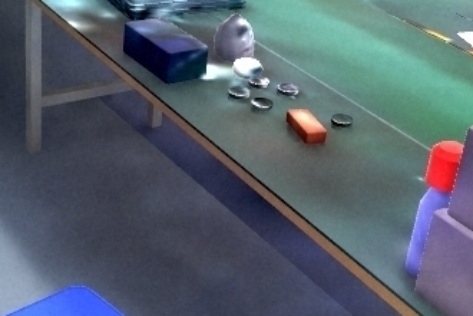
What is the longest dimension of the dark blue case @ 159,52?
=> roughly 0.18 metres
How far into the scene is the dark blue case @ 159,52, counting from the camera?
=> roughly 1.67 metres
